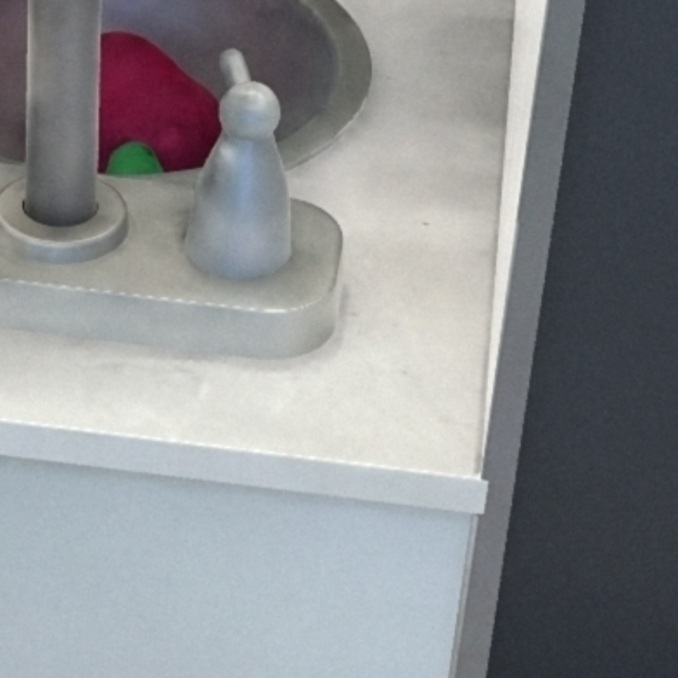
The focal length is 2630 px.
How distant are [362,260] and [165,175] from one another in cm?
6.8

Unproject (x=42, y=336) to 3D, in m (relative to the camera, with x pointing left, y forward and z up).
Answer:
(0.081, 0.719, 0.001)

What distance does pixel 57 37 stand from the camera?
688 mm

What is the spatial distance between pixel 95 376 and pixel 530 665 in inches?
5.81

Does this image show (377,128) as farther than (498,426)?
Yes

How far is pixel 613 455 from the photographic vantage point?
2.272ft

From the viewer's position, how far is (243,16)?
895 millimetres

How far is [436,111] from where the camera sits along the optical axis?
2.722 feet

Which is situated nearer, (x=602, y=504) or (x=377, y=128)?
(x=602, y=504)

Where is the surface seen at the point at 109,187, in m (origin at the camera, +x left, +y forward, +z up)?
(0.065, 0.741, 0.043)

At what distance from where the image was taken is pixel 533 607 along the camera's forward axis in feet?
2.383

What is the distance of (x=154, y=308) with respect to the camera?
71.3 centimetres

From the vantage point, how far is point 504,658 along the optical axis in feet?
2.423

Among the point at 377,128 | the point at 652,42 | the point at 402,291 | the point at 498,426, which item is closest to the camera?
the point at 652,42

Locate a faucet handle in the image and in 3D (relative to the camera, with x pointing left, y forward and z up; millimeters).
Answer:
[251, 239], at (24, 716, 27)

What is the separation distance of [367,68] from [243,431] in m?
0.189

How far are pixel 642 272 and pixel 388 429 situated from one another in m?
0.086

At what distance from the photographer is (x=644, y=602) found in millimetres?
722
